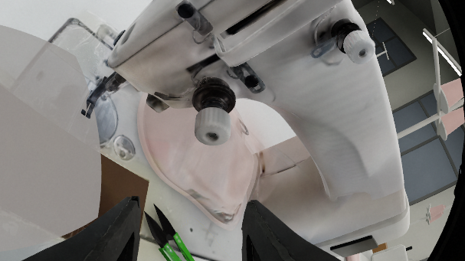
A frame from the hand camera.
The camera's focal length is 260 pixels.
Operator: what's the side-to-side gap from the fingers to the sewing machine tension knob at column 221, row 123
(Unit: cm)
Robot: 1.3 centimeters right.
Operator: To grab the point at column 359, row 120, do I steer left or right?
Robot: Right.
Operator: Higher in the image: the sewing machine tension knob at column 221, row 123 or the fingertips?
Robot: The sewing machine tension knob at column 221, row 123.
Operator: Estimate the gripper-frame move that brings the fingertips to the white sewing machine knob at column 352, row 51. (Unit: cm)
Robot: 7.1 centimeters right, then 5.9 centimeters up, then 3.2 centimeters forward.
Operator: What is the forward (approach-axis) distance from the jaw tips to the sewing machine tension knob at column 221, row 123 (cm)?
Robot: Roughly 4.3 centimeters.
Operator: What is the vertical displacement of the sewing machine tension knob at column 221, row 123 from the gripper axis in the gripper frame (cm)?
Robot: 1.8 centimeters up.
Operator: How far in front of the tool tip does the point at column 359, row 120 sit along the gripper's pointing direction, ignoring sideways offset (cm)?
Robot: Roughly 7.7 centimeters.
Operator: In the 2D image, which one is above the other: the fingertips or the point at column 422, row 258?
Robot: The fingertips.
